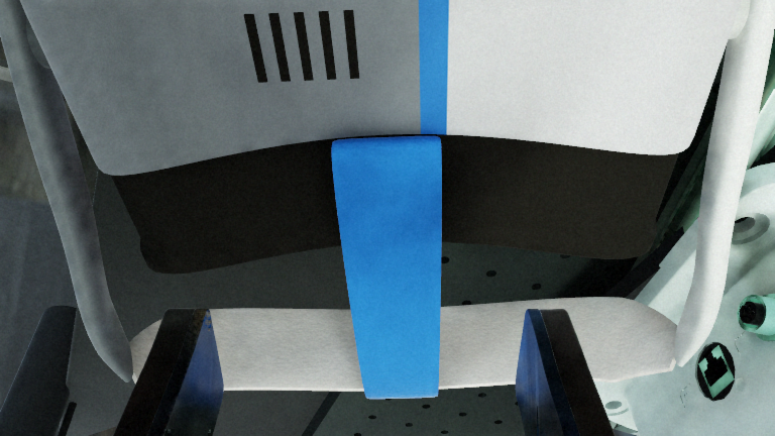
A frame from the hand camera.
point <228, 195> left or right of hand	Left
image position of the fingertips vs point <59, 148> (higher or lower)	Lower
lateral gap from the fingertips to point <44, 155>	Left: 8.7 cm
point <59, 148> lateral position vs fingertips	Left: 8.4 cm
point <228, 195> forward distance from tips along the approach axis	5.8 cm
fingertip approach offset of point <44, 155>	6.5 cm
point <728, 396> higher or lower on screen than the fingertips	Lower
